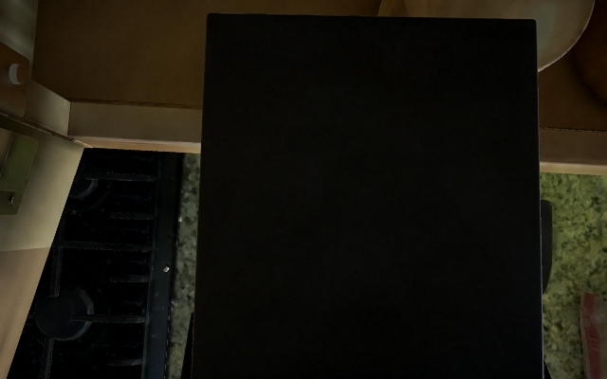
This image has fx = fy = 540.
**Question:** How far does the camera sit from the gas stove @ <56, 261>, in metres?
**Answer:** 0.761

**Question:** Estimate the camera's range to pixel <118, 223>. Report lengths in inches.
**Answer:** 32.0

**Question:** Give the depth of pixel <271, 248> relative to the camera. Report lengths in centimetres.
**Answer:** 10.9

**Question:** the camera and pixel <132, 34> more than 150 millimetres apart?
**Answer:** yes

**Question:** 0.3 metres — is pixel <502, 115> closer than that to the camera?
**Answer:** yes

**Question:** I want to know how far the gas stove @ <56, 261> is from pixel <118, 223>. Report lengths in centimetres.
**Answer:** 10.1

